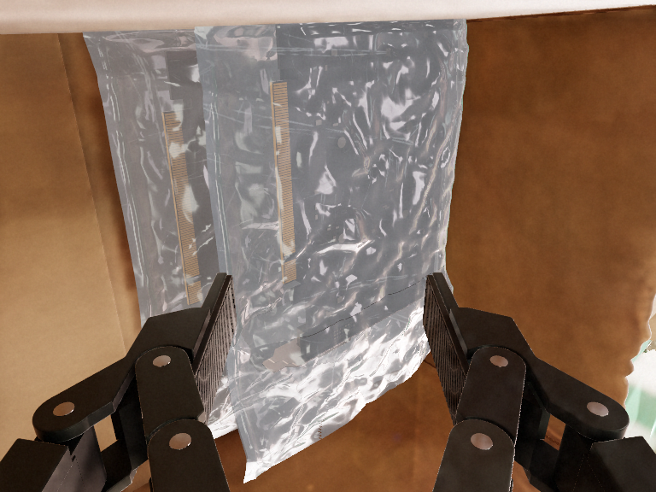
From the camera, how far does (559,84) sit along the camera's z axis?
0.23 metres

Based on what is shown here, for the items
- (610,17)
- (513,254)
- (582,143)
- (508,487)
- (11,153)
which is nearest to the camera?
(508,487)

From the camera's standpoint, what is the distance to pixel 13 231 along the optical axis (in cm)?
18.2

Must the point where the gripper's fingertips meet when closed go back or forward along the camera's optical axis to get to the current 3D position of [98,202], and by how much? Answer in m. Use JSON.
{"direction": "forward", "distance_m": 0.032}

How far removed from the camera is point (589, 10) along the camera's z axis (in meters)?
0.21

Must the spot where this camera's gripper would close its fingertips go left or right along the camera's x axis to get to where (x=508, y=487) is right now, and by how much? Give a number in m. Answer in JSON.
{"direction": "right", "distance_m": 0.030}

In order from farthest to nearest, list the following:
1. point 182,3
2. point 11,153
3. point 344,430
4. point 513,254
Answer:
point 344,430 > point 513,254 > point 11,153 > point 182,3

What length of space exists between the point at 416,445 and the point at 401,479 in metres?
0.03

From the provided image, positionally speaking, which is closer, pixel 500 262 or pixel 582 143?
pixel 582 143

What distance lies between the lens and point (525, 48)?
24.0 centimetres

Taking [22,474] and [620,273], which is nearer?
[22,474]

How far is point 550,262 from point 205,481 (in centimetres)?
22.1

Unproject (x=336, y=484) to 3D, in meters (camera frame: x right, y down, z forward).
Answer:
(0.004, 0.124, 0.260)

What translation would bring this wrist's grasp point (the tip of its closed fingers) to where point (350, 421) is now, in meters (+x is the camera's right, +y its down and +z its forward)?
(0.013, 0.090, 0.129)

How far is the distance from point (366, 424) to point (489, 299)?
0.341ft

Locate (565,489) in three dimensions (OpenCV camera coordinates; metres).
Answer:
(0.051, 0.052, 0.107)

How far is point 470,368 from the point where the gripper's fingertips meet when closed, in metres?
0.07

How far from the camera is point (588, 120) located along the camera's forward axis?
8.92 inches

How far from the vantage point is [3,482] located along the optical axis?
86 millimetres

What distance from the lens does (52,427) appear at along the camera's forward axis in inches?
3.86

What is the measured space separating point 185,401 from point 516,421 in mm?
67

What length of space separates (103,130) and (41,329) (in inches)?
3.27

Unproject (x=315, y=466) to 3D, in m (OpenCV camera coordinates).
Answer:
(-0.007, 0.119, 0.270)

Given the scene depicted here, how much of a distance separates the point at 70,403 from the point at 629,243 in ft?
0.75

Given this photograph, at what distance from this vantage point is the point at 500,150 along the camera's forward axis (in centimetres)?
26.3

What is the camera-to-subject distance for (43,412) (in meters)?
0.10

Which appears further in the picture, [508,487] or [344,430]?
[344,430]
